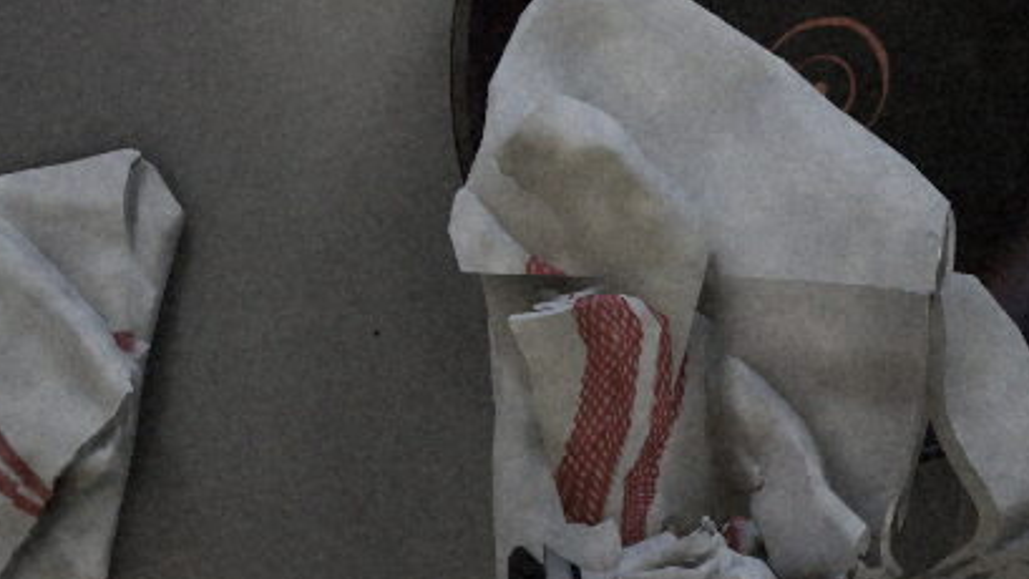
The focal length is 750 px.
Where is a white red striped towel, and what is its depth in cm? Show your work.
Pixel: (650, 373)
Edges: (493, 475), (942, 194)
Size in the image = √((942 - 493)² + (475 - 194)²) = 530 px
Actual size ≈ 10.0 cm
Distance = focal length · actual size / size in the image = 750 · 10.0 / 530 = 14.2 cm
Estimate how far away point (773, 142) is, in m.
0.136
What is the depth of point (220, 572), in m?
0.391
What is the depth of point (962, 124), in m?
0.331
